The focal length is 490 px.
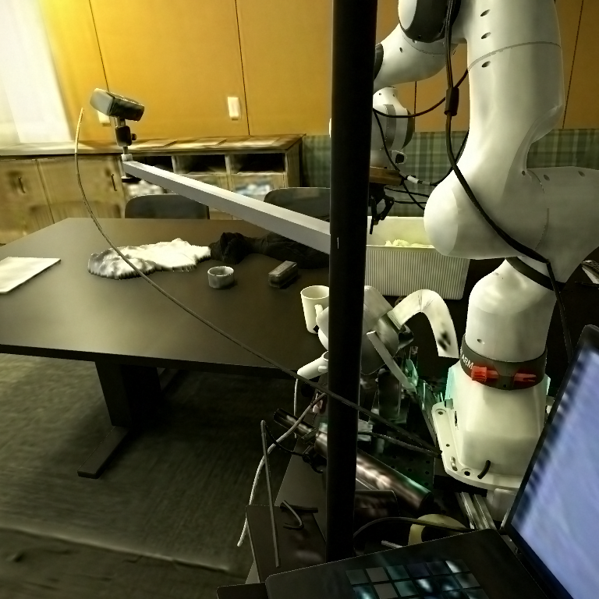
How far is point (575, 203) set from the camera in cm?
59.2

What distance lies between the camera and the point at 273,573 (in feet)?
1.899

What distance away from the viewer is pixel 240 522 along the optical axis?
1634 mm

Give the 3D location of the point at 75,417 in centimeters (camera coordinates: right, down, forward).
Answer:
(-100.4, 52.9, 219.1)

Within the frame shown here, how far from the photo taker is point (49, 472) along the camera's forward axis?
1893mm

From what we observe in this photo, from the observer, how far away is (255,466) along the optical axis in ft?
6.107

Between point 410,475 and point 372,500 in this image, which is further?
point 410,475

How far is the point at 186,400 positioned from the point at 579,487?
2.005 metres

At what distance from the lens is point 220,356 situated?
1.209 metres

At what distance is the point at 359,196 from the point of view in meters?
0.376

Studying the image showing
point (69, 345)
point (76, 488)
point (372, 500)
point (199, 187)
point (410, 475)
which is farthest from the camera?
point (76, 488)

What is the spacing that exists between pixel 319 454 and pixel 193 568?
96.7cm

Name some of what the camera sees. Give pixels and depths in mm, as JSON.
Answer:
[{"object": "white cloth", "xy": [178, 256], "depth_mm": 1770}]

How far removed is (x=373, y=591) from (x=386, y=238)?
1306 mm

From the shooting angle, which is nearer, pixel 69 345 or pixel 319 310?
pixel 319 310

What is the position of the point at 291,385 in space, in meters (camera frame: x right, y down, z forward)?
(-0.039, 0.409, 2.325)

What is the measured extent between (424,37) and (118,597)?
1.600 metres

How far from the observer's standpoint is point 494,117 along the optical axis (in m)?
0.598
